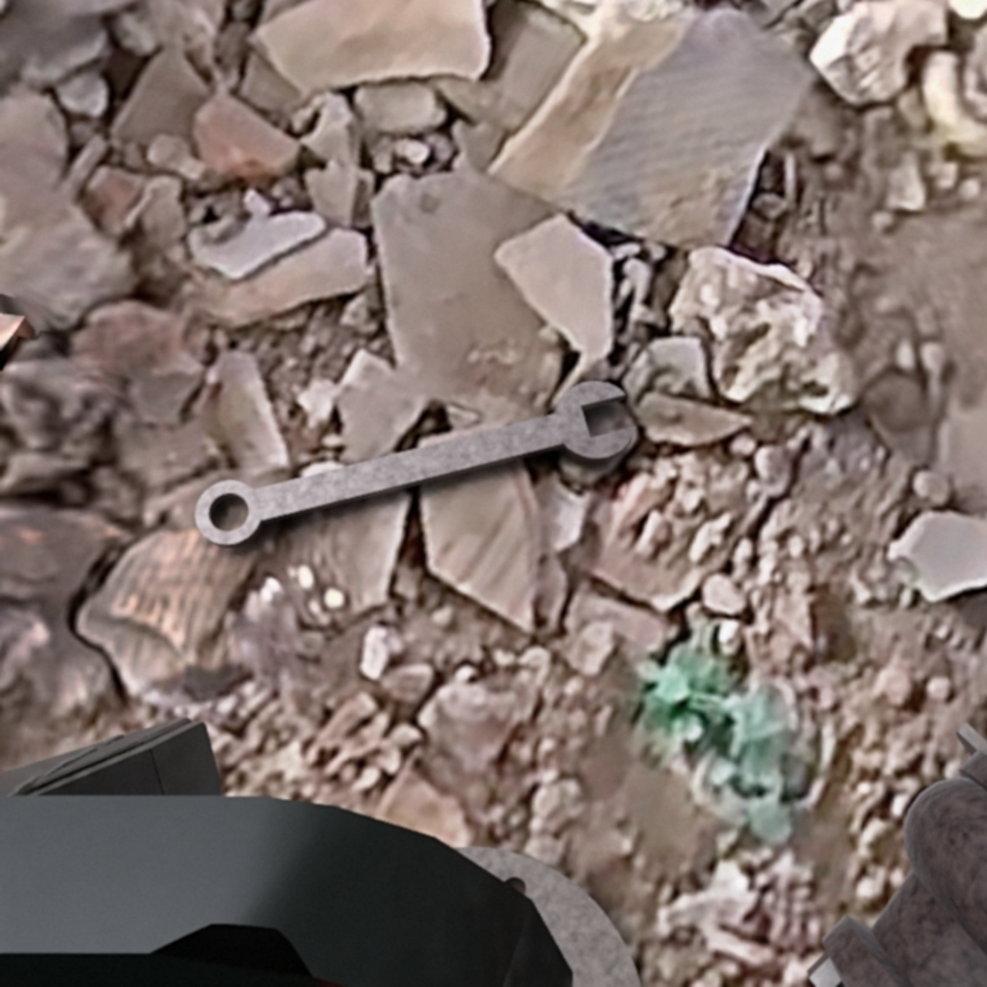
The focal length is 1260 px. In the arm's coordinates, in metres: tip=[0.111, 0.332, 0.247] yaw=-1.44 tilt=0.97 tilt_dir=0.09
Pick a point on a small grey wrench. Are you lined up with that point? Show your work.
Small grey wrench: pixel (398, 472)
Spot straight below the gripper: (518, 812)
Gap right in the image ≈ -0.035 m
Gap up in the image ≈ 0.089 m
Image right, in the arm's axes = (cos(yaw), sin(yaw)) = (cos(-1.44), sin(-1.44)) = (0.130, -0.991)
Image up, in the arm's axes = (-sin(yaw), cos(yaw)) = (0.991, 0.130)
Move = gap right * image right + gap up * image up = -0.035 * (0.130, -0.991) + 0.089 * (0.991, 0.130) = (0.084, 0.046) m
New position = tip + move = (0.111, 0.332) + (0.084, 0.046) = (0.195, 0.378) m
Length of the move = sqrt(0.084^2 + 0.046^2) = 0.096 m
Lined up (within 0.02 m)? 0.096 >= 0.02, so no
